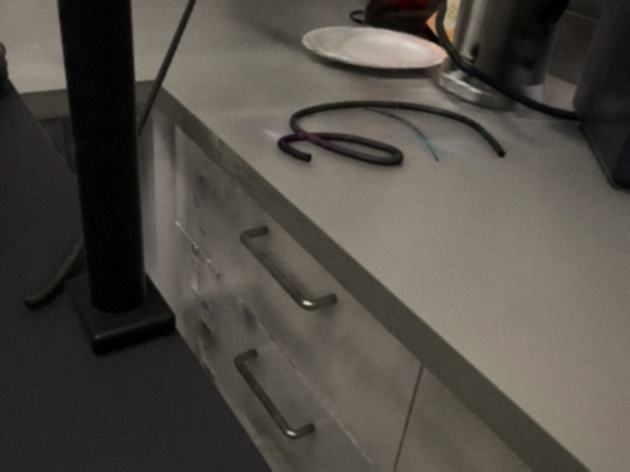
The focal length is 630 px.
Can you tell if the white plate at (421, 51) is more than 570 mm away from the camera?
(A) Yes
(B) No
(A) Yes

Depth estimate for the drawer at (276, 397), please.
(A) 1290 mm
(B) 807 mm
(B) 807 mm

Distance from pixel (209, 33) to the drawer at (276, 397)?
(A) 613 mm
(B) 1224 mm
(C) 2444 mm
(A) 613 mm

